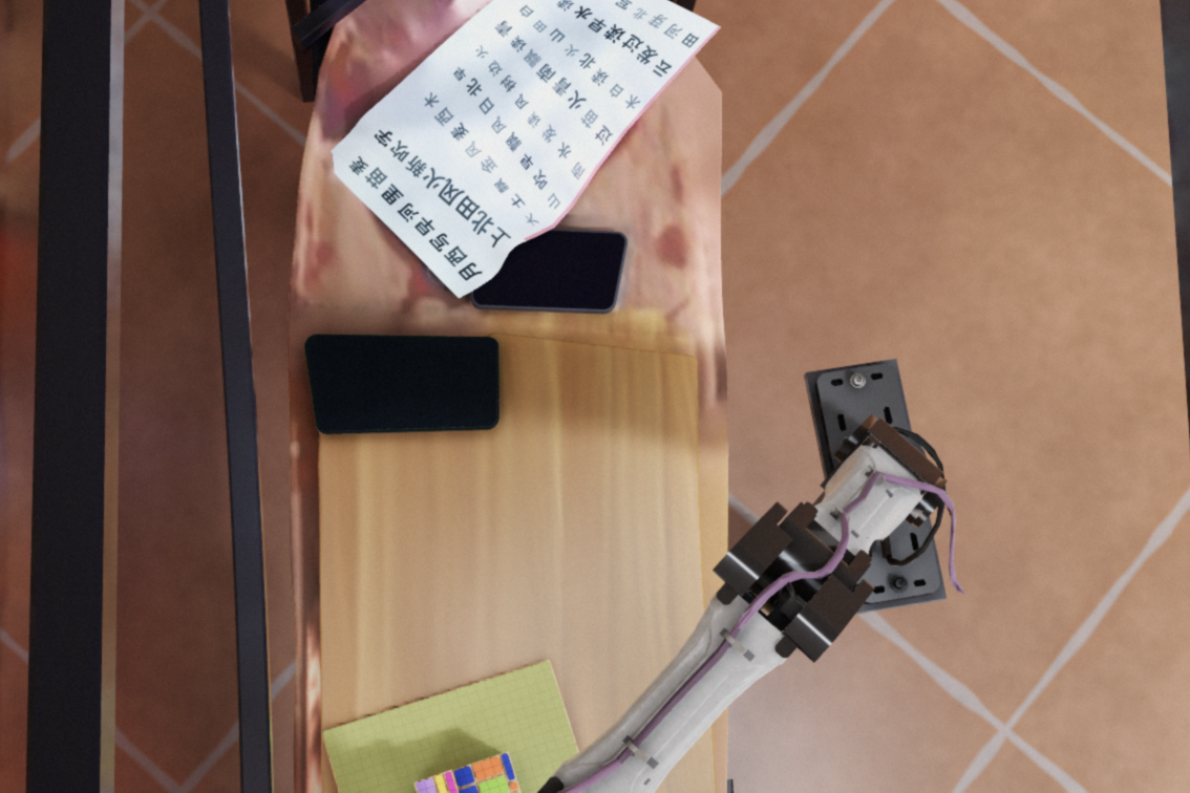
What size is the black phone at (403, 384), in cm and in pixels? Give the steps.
Actual size ≈ 15.9 cm
Opposite edges: (309, 384), (499, 384)
Size in the image = 499 - 309 = 190 px
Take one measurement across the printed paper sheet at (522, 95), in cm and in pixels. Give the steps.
Actual size ≈ 17.8 cm
Opposite edges: (458, 30), (597, 170)
Size in the image = sqrt((597 - 458)^2 + (170 - 30)^2) = 197 px
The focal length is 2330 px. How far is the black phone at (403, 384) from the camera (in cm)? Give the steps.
Distance from the camera = focal length * actual size / size in the image = 2330 * 15.9 / 190 = 195.0 cm
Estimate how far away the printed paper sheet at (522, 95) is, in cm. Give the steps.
Distance from the camera = focal length * actual size / size in the image = 2330 * 17.8 / 197 = 210.5 cm
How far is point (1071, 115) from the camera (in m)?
2.588
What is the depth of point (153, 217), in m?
2.495
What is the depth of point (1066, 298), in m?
2.535
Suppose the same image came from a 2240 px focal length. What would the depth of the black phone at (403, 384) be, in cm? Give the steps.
Distance from the camera = focal length * actual size / size in the image = 2240 * 15.9 / 190 = 187.5 cm
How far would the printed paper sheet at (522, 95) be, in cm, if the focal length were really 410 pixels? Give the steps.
Distance from the camera = focal length * actual size / size in the image = 410 * 17.8 / 197 = 37.0 cm
